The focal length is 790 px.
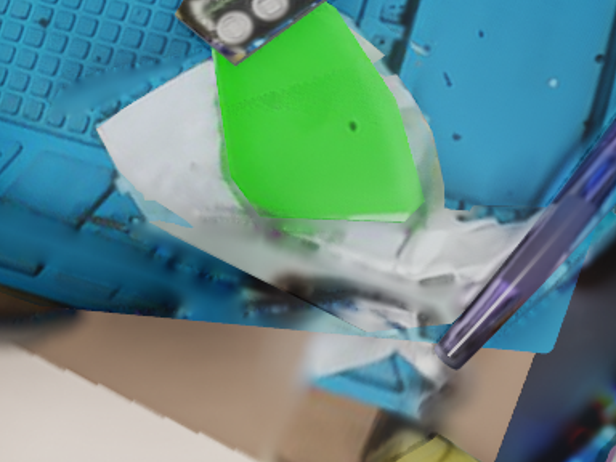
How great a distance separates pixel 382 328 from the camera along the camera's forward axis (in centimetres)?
23.6

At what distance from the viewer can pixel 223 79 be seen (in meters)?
0.242

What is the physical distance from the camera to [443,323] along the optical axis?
0.237m

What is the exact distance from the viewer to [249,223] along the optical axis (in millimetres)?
240

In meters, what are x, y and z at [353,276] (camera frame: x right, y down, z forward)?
(0.013, 0.013, 0.238)

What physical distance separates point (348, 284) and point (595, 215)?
7.2 cm

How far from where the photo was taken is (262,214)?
0.236 m

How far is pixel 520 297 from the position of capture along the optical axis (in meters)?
0.236

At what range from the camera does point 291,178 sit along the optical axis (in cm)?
23.7

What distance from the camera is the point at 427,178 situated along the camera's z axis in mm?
245

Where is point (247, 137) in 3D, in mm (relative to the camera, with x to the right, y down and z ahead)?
(-18, -29, 240)

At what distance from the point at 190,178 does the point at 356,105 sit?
5.5 centimetres

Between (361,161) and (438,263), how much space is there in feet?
0.123

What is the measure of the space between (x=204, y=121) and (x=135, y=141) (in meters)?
0.023
